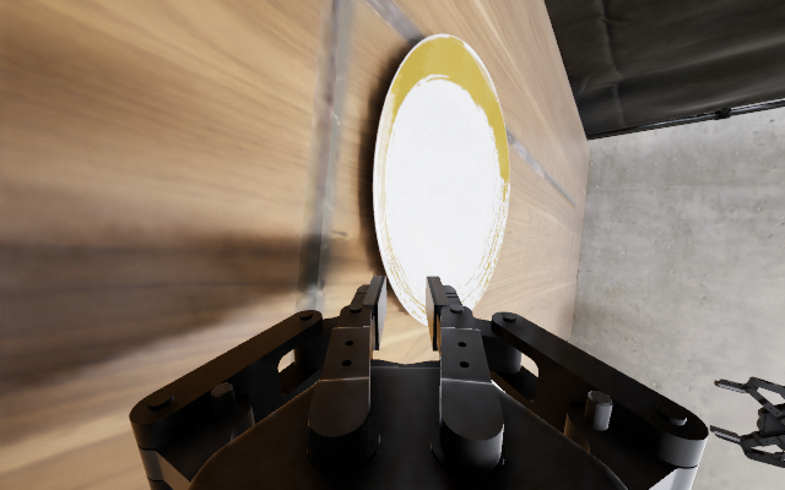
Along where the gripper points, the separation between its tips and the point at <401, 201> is 9.1 centimetres.
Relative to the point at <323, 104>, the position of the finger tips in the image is lower.
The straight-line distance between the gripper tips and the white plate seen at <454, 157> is 19.0 centimetres.
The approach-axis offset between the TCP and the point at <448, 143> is 15.9 centimetres.
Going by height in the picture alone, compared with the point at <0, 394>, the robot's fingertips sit higher.
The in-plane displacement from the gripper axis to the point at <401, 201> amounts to 0.4 centimetres left and 4.0 centimetres up.
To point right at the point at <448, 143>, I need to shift 3.9 centimetres right and 8.8 centimetres up.
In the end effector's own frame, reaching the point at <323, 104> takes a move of 5.0 centimetres left, 10.2 centimetres up and 4.3 centimetres forward.
